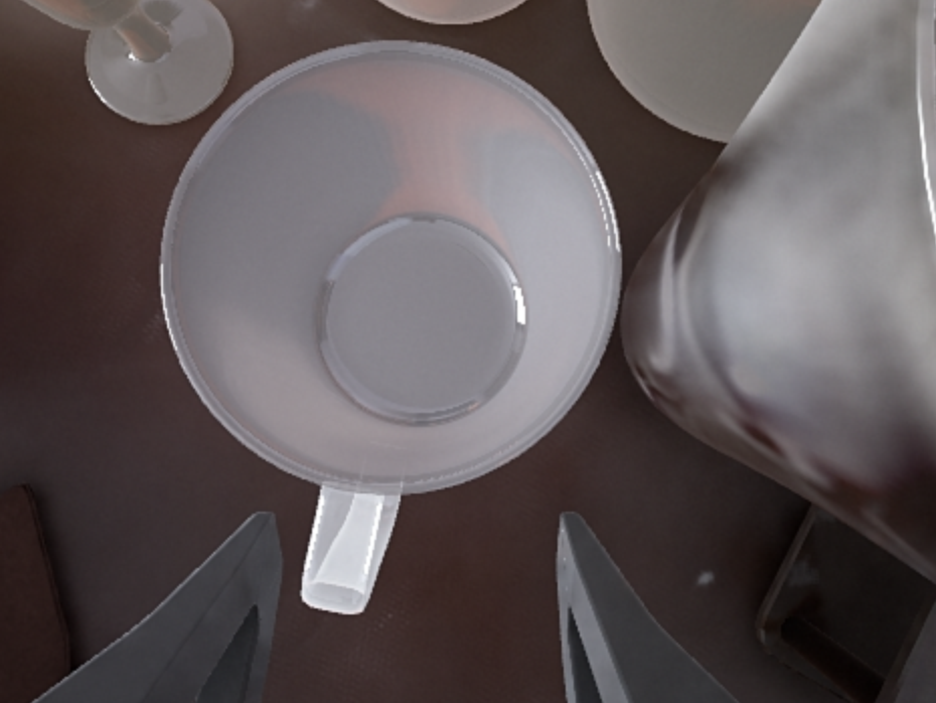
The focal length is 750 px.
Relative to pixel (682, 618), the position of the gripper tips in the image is higher.
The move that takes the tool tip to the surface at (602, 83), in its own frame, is 47mm right, 48mm up and 125mm forward.
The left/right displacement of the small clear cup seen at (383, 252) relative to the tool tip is 15mm left.
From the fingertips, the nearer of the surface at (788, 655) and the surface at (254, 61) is the surface at (788, 655).
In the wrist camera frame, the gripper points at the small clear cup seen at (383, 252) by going up.
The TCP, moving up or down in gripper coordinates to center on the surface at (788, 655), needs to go 72mm down.
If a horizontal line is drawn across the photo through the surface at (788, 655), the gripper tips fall above it.
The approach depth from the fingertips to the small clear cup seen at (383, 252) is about 90mm.
